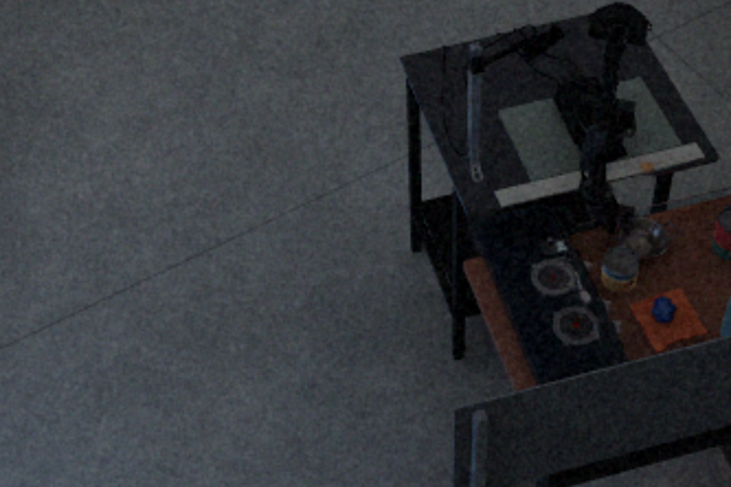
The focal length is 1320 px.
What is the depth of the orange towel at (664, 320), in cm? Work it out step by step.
True size ≈ 10.3 cm
Opposite edges: (643, 329), (693, 309)
Size in the image = √((693 − 643)² + (329 − 309)²) = 54 px
Distance = focal length × true size / size in the image = 1320 × 10.3 / 54 = 251.8 cm
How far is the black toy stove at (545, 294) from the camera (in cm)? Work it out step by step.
True size ≈ 17.1 cm
Opposite edges: (506, 311), (590, 275)
Size in the image = √((590 − 506)² + (311 − 275)²) = 91 px
Distance = focal length × true size / size in the image = 1320 × 17.1 / 91 = 248.0 cm
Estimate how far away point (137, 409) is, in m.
3.125
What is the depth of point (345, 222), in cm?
347.0
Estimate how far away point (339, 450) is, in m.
3.014
